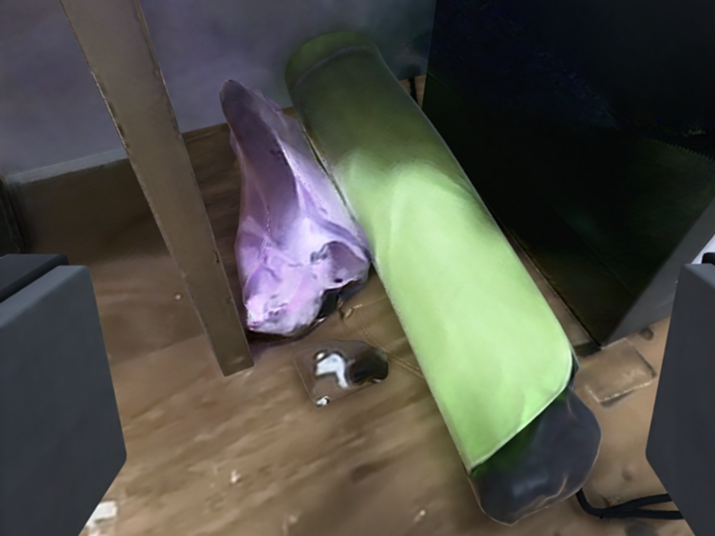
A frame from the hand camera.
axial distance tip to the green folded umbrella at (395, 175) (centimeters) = 19.8
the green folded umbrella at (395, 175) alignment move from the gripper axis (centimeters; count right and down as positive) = 0.4, 1.7
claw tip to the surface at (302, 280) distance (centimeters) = 17.4
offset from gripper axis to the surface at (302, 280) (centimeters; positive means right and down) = -3.6, 5.4
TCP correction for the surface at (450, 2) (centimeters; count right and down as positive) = 3.1, -5.9
